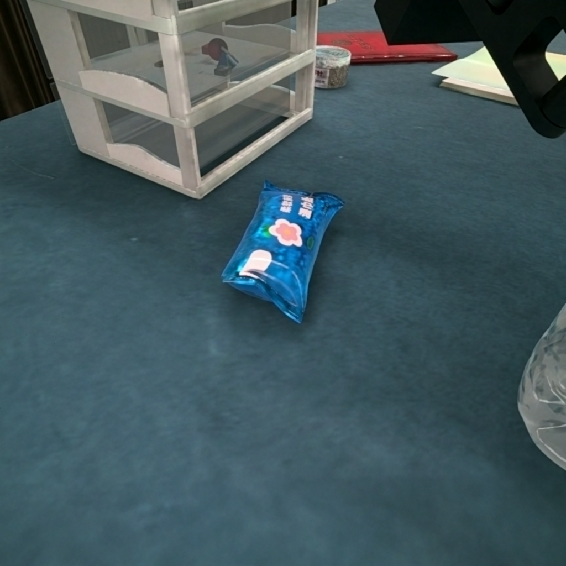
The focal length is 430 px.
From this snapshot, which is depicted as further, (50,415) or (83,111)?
(83,111)

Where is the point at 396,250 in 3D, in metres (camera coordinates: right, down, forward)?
(0.084, -0.024, 0.316)

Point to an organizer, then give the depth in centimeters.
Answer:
(120,58), 32.4 centimeters

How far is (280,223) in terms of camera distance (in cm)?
27.8

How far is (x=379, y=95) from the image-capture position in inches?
21.88

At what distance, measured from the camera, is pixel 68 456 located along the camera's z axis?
194 mm

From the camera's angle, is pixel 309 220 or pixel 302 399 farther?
pixel 309 220

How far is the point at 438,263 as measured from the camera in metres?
0.306

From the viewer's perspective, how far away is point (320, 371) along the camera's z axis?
0.234 metres

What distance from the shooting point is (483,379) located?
0.235 m

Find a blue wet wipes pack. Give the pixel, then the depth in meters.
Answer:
(289, 239), 0.267 meters

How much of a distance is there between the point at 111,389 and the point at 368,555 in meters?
0.143

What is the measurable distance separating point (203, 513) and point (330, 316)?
13.0 cm

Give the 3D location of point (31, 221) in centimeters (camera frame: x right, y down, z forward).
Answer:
(-19.1, -4.7, 32.4)

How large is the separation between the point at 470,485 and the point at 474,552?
2.8cm

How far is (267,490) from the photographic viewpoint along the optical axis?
18.7 cm

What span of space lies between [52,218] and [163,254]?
10.1cm

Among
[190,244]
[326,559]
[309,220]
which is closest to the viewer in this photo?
[326,559]

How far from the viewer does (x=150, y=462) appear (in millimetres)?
194
